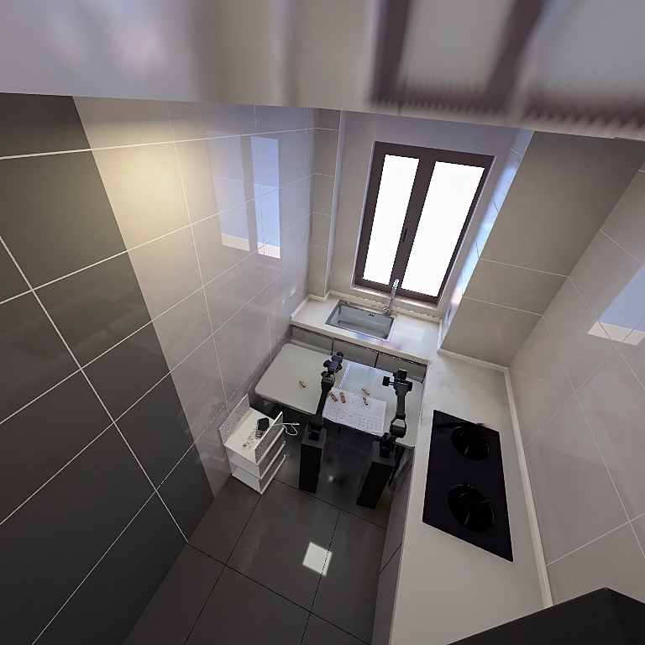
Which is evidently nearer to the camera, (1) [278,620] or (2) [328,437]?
(1) [278,620]

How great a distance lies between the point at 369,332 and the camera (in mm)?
2929

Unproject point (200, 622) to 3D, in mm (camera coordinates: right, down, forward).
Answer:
(-706, 1735, 1672)

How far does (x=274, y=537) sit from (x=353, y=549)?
0.56 meters

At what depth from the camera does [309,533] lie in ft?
6.75

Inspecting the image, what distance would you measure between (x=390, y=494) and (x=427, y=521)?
0.96 metres

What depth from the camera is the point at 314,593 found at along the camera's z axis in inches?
71.20

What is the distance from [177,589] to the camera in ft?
5.82

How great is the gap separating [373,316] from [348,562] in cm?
194.4

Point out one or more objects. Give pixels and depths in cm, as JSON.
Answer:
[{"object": "white perforated rack", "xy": [246, 440], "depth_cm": 208.4}, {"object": "steel sink", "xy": [351, 317], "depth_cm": 297.9}, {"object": "white printed sheet", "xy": [353, 416], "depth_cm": 204.6}, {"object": "black stove hob", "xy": [455, 493], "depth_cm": 153.3}]

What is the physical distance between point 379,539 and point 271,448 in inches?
39.14

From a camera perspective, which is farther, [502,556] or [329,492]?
[329,492]

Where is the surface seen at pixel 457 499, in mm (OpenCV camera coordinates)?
(693, 909, 1488)

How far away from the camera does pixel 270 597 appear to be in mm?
1779

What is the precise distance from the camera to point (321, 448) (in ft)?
6.07

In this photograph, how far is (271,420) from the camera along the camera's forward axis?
7.293ft

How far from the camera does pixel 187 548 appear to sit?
193.8 cm

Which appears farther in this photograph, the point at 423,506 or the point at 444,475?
the point at 444,475
